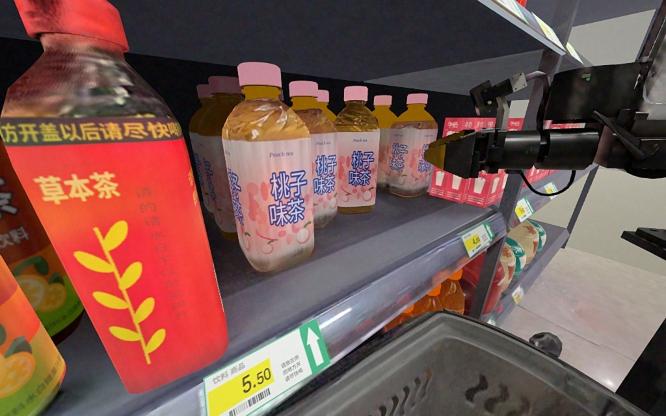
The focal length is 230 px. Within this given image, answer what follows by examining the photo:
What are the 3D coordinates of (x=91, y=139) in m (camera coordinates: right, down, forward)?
(-0.106, -0.030, 0.100)

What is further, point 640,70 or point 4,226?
point 640,70

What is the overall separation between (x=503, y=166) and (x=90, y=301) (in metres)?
0.454

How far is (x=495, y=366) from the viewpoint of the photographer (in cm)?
31.9

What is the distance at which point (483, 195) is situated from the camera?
0.459 meters

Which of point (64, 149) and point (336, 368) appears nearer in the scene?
point (64, 149)

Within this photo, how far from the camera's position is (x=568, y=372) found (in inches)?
10.93

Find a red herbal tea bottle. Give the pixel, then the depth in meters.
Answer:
(103, 216), 0.110 meters

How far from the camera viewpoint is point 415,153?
0.481 metres

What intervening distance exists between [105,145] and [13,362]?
0.425 feet

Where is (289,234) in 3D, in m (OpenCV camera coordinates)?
(-0.049, 0.030, 0.259)

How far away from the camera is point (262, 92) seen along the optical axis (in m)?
0.223

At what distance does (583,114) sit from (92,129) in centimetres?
46.2

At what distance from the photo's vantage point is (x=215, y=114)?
27.9cm

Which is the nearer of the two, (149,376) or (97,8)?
(97,8)

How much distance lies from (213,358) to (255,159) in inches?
6.36

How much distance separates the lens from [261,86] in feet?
0.725

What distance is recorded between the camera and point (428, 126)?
47.2 centimetres
